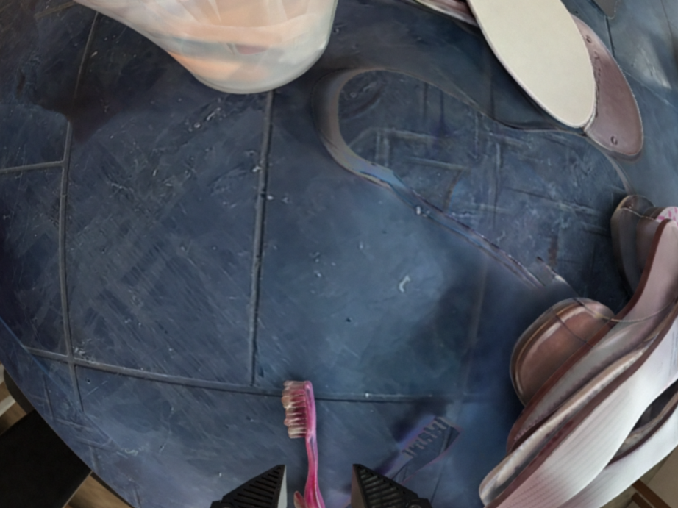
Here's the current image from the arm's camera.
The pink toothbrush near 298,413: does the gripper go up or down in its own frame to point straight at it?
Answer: Move up.
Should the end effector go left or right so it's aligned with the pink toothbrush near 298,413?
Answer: Left, that's it.
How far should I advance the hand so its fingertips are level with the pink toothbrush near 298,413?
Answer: 0.007 m more.
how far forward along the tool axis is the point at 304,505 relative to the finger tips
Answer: Roughly 0.025 m ahead of the tips.
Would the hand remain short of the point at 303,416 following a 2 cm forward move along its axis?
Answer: no
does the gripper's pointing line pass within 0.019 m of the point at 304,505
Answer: no
